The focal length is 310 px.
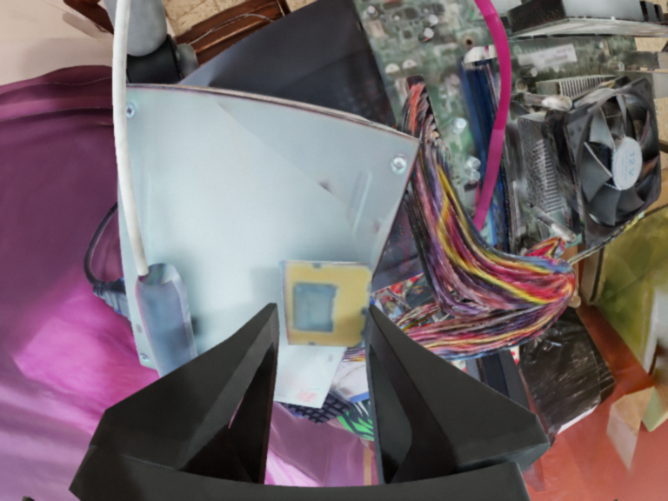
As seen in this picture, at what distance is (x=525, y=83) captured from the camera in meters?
0.149

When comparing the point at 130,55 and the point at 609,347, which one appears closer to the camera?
the point at 130,55

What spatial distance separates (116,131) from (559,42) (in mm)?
246

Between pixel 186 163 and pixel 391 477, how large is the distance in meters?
0.123

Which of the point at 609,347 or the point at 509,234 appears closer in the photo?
the point at 509,234

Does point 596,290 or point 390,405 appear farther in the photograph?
point 596,290

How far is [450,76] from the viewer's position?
15.2cm

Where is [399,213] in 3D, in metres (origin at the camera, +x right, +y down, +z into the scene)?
(0.043, -0.024, 0.199)

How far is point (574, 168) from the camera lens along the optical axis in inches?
4.57

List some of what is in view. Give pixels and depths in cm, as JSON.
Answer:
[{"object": "black power cord", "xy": [91, 276], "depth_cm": 15.8}, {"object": "gold processor chip", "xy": [307, 286], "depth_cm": 10.2}, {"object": "black cpu fan cooler", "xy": [591, 175], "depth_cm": 11.7}, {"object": "pink flat cable", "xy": [503, 54], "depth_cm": 10.0}]

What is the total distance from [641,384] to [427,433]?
117.0 cm

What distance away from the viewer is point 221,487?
0.031 meters

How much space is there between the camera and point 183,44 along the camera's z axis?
10.30 inches

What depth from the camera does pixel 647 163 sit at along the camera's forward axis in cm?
10.8

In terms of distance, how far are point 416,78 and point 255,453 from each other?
176mm

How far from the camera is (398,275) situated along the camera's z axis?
0.222 metres

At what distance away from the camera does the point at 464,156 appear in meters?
0.174

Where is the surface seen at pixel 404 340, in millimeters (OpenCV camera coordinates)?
(19, 24, 77)
